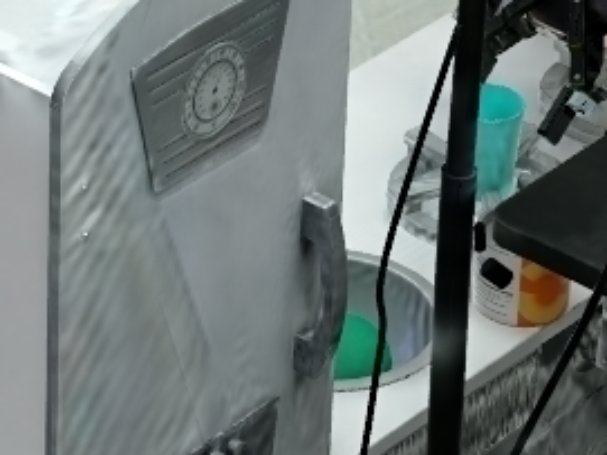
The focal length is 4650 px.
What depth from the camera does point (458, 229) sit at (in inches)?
95.60

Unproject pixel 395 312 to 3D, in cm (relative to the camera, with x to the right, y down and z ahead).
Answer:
(6.1, 5.7, 311.4)

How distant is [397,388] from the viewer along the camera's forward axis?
3.000m

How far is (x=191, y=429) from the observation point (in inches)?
109.38

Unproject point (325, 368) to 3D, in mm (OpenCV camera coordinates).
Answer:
(14, 86, 2833)

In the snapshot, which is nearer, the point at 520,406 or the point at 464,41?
the point at 464,41

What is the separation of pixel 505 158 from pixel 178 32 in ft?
1.907

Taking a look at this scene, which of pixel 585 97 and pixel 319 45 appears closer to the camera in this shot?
pixel 319 45

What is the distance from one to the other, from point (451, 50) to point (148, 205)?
33.4 cm

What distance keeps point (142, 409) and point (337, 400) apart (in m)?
0.285

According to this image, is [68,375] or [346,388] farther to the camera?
[346,388]

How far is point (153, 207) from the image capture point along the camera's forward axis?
2.656 metres

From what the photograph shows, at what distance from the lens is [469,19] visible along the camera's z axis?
2.362m

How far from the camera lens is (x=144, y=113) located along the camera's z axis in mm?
2609

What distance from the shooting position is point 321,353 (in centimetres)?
281.9

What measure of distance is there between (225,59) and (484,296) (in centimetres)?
46.6

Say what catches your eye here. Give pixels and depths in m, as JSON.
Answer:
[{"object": "toy fridge", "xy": [153, 310], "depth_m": 2.697}]

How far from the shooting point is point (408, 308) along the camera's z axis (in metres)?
3.105
